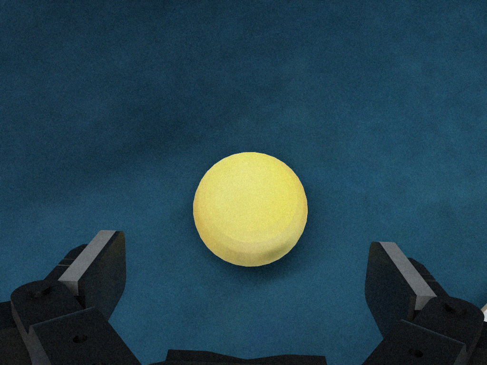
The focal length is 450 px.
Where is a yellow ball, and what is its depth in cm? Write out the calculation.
Position in the image: (262, 190)
Edge pixels: (193, 209), (307, 209)
Apparent size = 307 − 193 = 114 px
Physical size ≈ 4.9 cm
Depth = focal length × physical size / apparent size = 450 × 4.9 / 114 = 19.3 cm
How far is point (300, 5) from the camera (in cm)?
27.3
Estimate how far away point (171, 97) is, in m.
0.25
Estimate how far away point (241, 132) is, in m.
0.24
